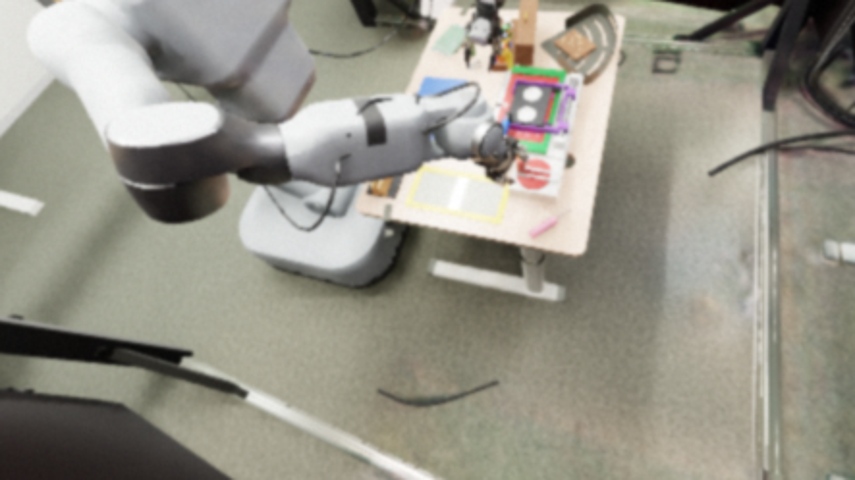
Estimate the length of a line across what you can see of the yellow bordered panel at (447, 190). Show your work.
True size ≈ 25.7 cm
Edge pixels: (413, 184), (507, 203)
Size in pixels = √((507 − 413)² + (203 − 184)²) = 96 px
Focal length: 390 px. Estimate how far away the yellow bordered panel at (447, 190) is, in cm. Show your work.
Distance from the camera = focal length × true size ÷ size in pixels = 390 × 25.7 ÷ 96 = 104.4 cm
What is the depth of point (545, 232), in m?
0.927
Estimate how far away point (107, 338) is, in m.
1.240
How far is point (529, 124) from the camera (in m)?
0.978
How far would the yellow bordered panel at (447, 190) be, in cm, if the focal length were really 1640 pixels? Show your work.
Distance from the camera = focal length × true size ÷ size in pixels = 1640 × 25.7 ÷ 96 = 439.0 cm
